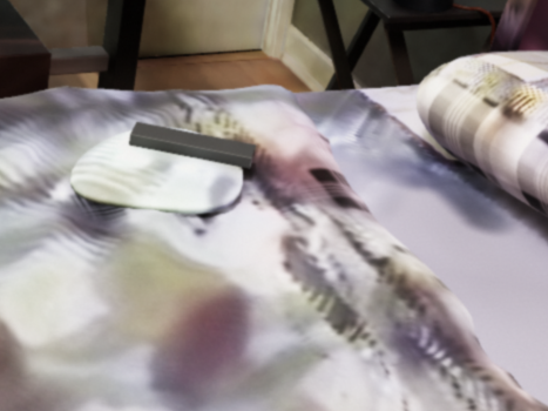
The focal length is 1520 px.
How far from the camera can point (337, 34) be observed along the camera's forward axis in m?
3.167

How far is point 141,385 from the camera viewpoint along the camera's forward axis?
1.710m

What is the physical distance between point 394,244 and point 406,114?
442 mm

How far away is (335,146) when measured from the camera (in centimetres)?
229.2

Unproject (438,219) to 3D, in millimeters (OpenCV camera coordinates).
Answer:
(230, 19, 2146)

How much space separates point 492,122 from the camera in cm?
212.1

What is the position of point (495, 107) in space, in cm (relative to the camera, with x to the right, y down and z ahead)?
(30.9, -13.7, 213.2)

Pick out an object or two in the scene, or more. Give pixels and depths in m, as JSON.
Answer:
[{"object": "remote control", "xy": [200, 147], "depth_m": 2.103}]

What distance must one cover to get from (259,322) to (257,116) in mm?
515

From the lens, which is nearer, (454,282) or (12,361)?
(12,361)

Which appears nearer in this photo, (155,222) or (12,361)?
(12,361)

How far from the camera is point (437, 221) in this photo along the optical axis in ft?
7.021

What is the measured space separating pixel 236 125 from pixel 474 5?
74.7 cm

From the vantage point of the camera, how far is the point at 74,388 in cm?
167.3

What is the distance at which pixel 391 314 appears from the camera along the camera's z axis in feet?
6.201

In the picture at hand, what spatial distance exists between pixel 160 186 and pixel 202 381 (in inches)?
14.46

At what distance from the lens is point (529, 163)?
204.8cm

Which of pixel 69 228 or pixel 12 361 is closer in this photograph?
pixel 12 361
